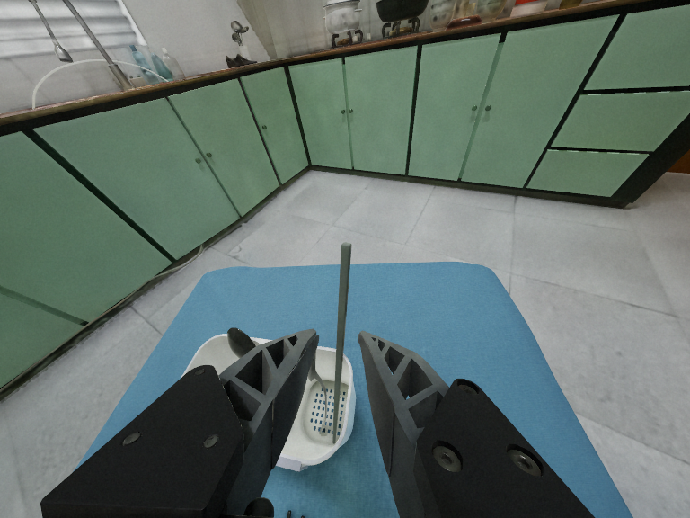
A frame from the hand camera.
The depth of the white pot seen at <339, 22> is 130cm.
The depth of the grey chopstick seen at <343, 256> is 14cm.
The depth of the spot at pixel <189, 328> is 36cm.
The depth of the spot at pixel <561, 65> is 89cm.
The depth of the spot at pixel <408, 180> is 162cm.
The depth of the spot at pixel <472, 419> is 5cm.
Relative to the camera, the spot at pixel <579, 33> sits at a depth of 82cm.
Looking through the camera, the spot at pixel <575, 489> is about 20cm away.
